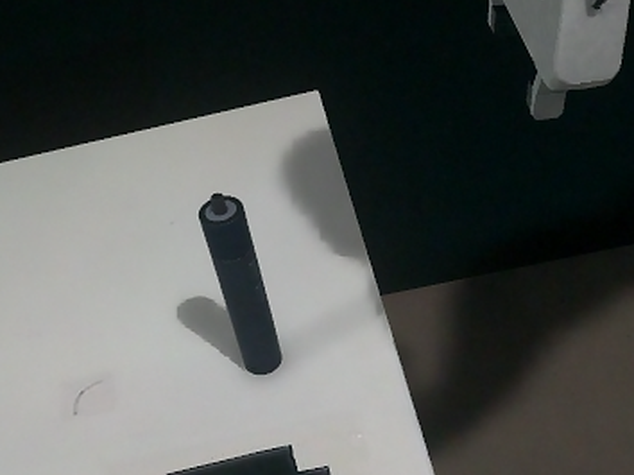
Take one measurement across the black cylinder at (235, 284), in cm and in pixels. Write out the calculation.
True size ≈ 3.4 cm
Edge pixels: (220, 289), (262, 278)
Size in the image = √((262 - 220)² + (289 - 278)²) = 43 px
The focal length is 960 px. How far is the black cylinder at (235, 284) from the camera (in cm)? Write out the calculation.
Distance from the camera = focal length · true size / size in the image = 960 · 3.4 / 43 = 75.9 cm
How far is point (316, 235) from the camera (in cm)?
93.2
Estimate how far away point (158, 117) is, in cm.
242.7
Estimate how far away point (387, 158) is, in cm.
218.2
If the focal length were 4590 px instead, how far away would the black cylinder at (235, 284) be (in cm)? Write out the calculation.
Distance from the camera = focal length · true size / size in the image = 4590 · 3.4 / 43 = 362.9 cm
